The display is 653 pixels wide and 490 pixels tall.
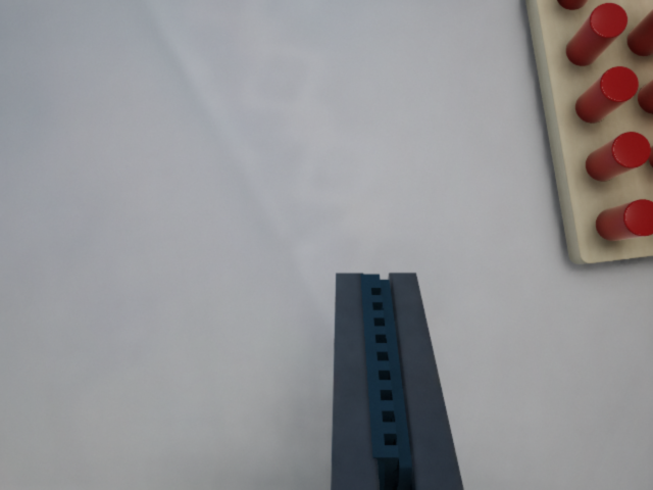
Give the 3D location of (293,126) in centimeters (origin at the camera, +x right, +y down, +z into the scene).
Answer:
(-1.7, -6.0, 26.8)

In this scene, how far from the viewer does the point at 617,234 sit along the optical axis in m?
0.217

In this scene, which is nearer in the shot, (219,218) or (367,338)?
(367,338)

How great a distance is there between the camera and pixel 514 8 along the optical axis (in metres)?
0.259

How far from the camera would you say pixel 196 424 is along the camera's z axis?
0.266 m

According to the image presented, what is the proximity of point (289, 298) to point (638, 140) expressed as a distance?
16.5 centimetres

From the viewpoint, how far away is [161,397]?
0.269 meters

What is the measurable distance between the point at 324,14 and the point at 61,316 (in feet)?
0.679

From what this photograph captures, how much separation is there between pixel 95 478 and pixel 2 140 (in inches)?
7.29

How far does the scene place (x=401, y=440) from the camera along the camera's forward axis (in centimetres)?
8.5

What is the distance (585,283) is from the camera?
24.7 cm

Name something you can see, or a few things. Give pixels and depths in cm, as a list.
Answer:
- red peg (613, 83): 20.8 cm

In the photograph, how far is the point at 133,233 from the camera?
275 mm

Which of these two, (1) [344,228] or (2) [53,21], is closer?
(1) [344,228]

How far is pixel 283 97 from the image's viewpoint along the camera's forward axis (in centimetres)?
27.0

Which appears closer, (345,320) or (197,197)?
(345,320)

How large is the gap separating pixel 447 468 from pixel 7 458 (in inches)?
11.01

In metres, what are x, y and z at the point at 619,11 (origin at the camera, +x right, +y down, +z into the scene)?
(0.116, -0.092, 0.210)
